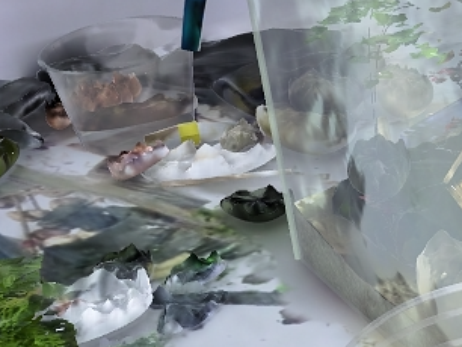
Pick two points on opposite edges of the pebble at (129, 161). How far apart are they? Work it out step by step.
Actual size: about 4.0 cm
Endpoints: (111, 172), (163, 144)
Size in the image = sqrt((163 - 111)^2 + (172 - 144)^2) = 59 px
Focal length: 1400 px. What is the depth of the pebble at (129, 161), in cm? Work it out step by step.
Distance from the camera = focal length * actual size / size in the image = 1400 * 4.0 / 59 = 94.9 cm
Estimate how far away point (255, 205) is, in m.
0.890
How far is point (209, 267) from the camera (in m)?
0.834
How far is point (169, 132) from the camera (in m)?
1.010
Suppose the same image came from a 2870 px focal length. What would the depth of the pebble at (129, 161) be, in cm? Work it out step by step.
Distance from the camera = focal length * actual size / size in the image = 2870 * 4.0 / 59 = 194.6 cm
